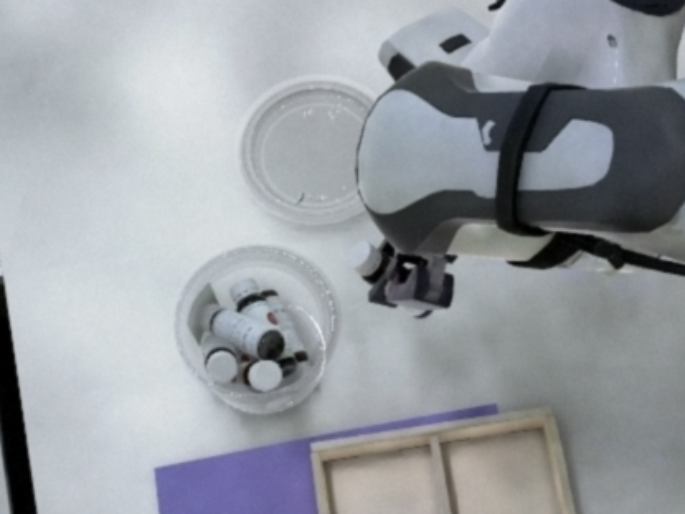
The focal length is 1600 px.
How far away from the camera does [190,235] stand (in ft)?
4.17

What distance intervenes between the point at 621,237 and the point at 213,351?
0.53 m

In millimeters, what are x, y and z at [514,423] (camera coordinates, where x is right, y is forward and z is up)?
(126, 1173, -123)

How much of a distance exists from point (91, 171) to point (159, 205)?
0.212 ft

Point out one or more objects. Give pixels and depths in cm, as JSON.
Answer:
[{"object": "clear plastic bowl", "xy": [306, 314], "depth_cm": 123.7}]

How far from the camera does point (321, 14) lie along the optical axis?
1346 millimetres

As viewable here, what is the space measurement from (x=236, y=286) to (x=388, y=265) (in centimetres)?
16.2

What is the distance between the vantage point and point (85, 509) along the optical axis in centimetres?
118.6

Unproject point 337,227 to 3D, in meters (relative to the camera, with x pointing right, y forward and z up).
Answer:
(-0.004, 1.267, 0.023)

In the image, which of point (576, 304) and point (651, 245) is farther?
point (576, 304)

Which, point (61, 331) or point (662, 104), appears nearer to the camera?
point (662, 104)

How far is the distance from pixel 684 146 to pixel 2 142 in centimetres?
78.9

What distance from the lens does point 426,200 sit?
78.4cm

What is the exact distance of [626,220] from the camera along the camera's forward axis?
0.66m

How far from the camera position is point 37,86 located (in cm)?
133.2

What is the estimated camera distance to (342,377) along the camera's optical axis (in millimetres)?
1217

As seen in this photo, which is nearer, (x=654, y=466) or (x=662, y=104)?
(x=662, y=104)

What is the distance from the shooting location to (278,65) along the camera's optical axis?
132.9cm
